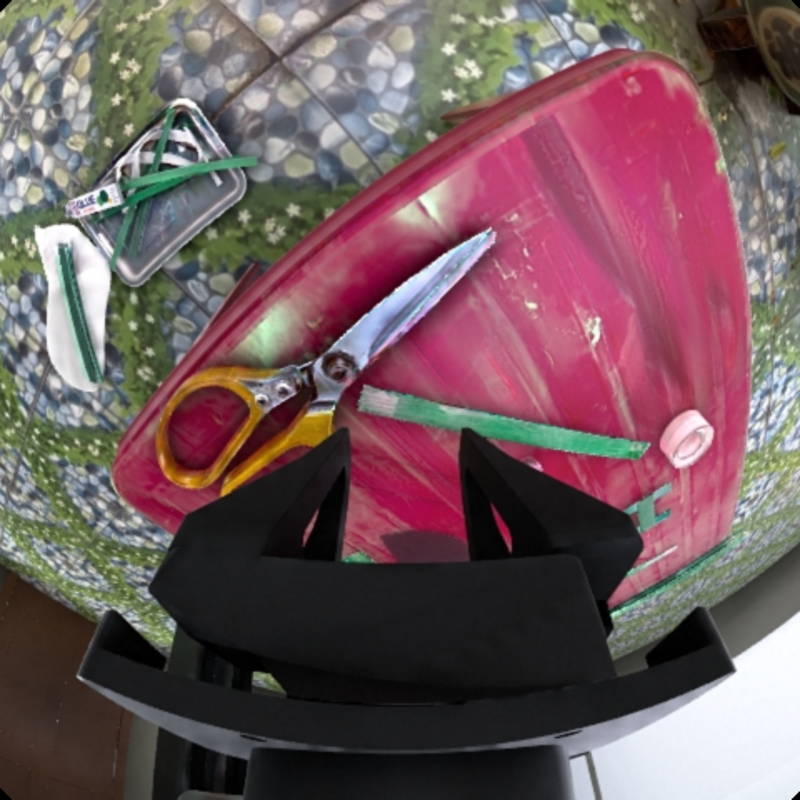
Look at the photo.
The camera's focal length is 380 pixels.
Based on this wrist cam shot, is the yellow handled scissors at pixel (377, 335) left of where the TCP is now? Yes or no?
Yes
The spot at pixel (444, 239) vs the short green strip at (575, 439), closer to tool tip?
The spot at pixel (444, 239)
how far is the hand from the spot at pixel (615, 174) at the finger tips
(Unit: centimetres)
14.3 cm
In the approach direction, what's the distance between the fingertips and the yellow handled scissors? (Unit: centimetres)
3.9 cm
